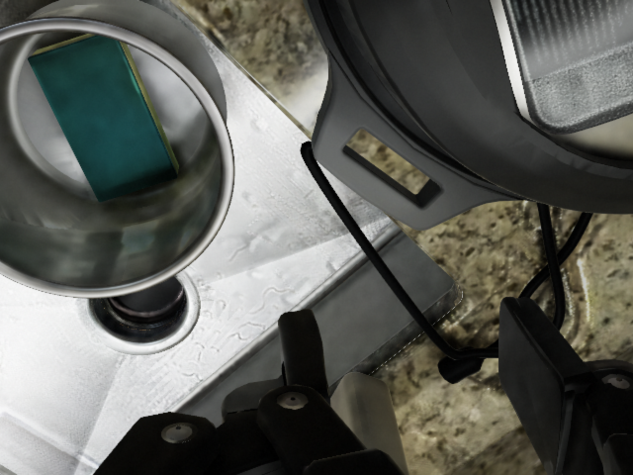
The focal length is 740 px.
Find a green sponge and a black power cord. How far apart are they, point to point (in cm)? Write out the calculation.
Green sponge: at (97, 122), depth: about 58.1 cm
Black power cord: at (450, 369), depth: about 54.7 cm
Difference across the image: about 32.9 cm
Depth difference = 58.1 - 54.7 = 3.4 cm
Total distance = sqrt(difference across the image^2 + depth difference^2) = sqrt(32.9^2 + 3.4^2) = 33.1 cm
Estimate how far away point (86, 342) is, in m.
0.720
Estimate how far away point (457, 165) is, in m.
0.282
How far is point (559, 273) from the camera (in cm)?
52.3
